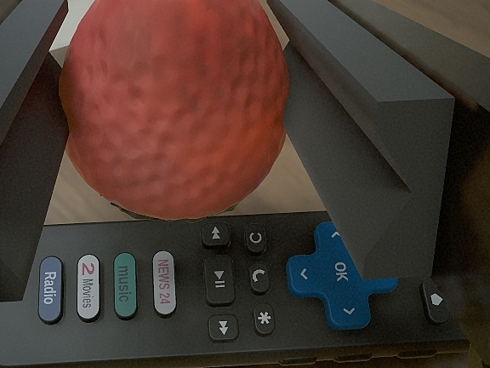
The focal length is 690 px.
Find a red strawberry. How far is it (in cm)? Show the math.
Position in the image: (151, 147)
Endpoints: (64, 111), (283, 111)
Size in the image = 283 - 64 = 219 px
Actual size ≈ 3.6 cm
Depth = focal length * actual size / size in the image = 690 * 3.6 / 219 = 11.3 cm
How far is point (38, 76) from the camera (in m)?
0.115
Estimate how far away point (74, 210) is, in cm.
21.0
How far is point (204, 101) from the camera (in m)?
0.103
